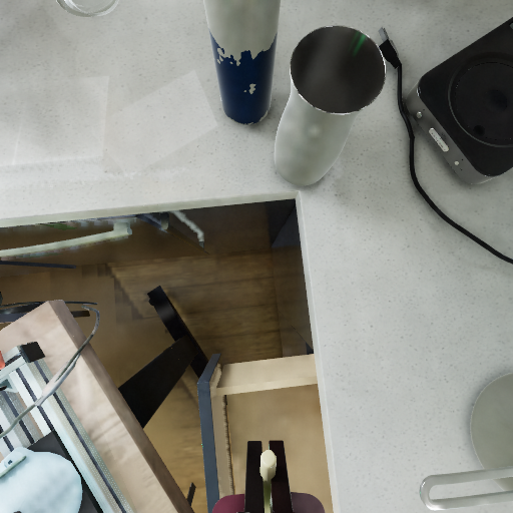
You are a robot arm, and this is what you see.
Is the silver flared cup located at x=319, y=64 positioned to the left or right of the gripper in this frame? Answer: Right
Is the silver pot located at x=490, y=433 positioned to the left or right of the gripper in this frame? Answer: Right
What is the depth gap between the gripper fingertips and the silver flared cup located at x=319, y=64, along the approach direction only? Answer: 10.3 cm
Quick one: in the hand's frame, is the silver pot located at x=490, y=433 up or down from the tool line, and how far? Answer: Down by 10.2 cm
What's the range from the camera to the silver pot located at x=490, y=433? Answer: 29.1 cm
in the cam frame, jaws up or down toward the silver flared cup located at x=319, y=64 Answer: Up
